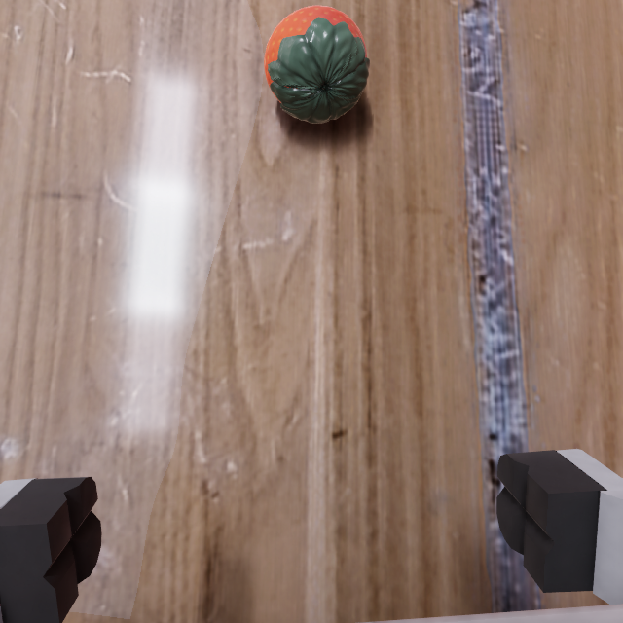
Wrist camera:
In this picture, how far from the camera is the point at 549,51 in millimeters? Reply in plain English.
=> Close to 231 millimeters.
The point at 452,386 to the point at 549,51, how far in millimeters? Reply in plain English.
=> 176 millimeters or so.
Between the point at 452,386 and the point at 5,562, which is at greater depth? Reply in plain English.
=> Looks like the point at 452,386.
How far away from the viewer does the point at 511,202 sit in millimeters? Reply in plain English.
=> Approximately 214 millimeters.
What's the camera depth reading for the point at 316,309 in millimeters? Reply in plain English.
=> 197 millimeters from the camera.
the depth at the point at 272,216 in millimeters? Reply in plain English.
=> Close to 202 millimeters.
